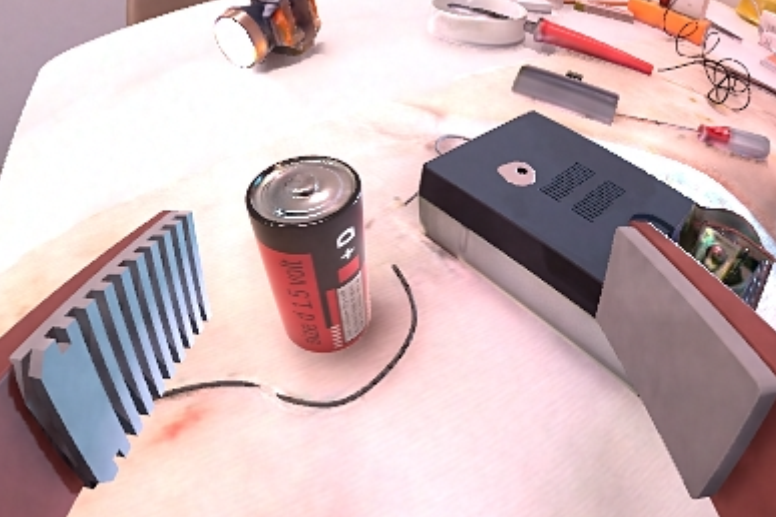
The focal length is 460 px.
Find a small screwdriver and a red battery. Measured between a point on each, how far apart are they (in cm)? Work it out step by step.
Small screwdriver: pixel (730, 139), depth ≈ 24.5 cm
Red battery: pixel (331, 269), depth ≈ 12.1 cm
Gap across the image ≈ 24.7 cm
Depth gap = 24.5 − 12.1 = 12.4 cm
Straight-line distance = √(gap across the image² + depth gap²) = √(24.7² + 12.4²) = 27.6 cm
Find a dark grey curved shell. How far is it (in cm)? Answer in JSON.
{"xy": [590, 103], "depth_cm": 26.6}
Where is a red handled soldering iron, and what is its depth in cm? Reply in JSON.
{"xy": [580, 45], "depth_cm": 33.4}
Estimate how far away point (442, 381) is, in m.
0.144
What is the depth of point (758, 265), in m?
0.144
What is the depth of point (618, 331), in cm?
6.8
